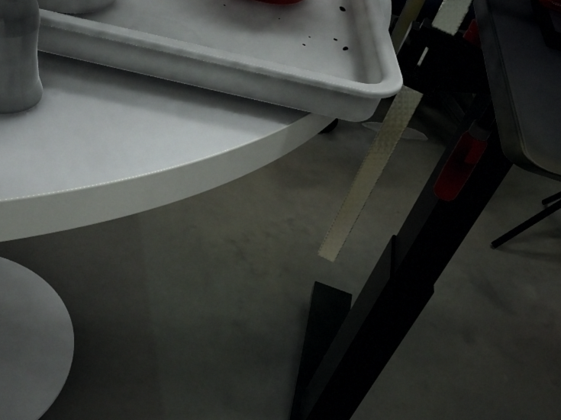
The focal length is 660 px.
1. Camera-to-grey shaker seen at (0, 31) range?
approx. 30.6cm
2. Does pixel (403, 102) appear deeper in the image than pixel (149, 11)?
yes
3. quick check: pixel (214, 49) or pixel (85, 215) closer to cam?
pixel (85, 215)
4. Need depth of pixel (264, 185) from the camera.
approx. 153.3cm
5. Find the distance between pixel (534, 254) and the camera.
approx. 161.5cm
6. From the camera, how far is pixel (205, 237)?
approx. 135.3cm
